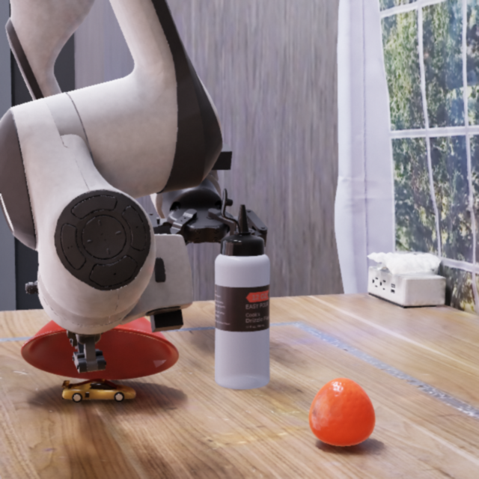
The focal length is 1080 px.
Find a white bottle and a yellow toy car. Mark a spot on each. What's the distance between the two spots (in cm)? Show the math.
White bottle: pixel (242, 320), depth ≈ 115.7 cm
Yellow toy car: pixel (110, 391), depth ≈ 111.9 cm
Difference in the image plane ≈ 15.4 cm
Depth difference = 115.7 - 111.9 = 3.8 cm
Total distance = √(difference in the image plane² + depth difference²) = √(15.4² + 3.8²) = 15.9 cm
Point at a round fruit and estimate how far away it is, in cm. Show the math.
Position in the image: (349, 420)
Edges: (318, 391), (365, 439)
Apparent size = √((365 - 318)² + (439 - 391)²) = 67 px
Real size ≈ 6.0 cm
Distance from the camera = focal length · real size / apparent size = 1080 · 6.0 / 67 = 96.7 cm
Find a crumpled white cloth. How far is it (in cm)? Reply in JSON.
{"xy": [426, 264], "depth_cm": 169.0}
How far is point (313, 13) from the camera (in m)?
2.995
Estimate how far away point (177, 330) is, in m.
1.492
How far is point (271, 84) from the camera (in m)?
2.979
